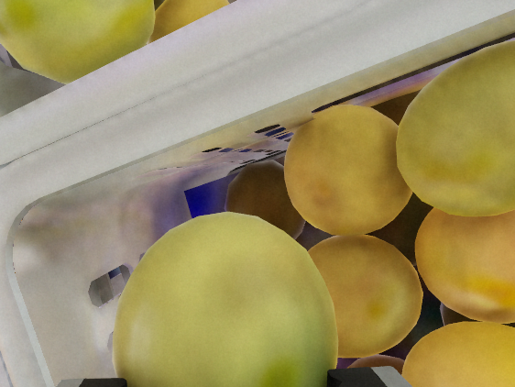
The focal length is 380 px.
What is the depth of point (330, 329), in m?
0.083
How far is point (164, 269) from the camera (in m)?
0.080
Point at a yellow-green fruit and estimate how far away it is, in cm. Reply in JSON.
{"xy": [487, 121], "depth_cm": 10.4}
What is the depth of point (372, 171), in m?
0.143
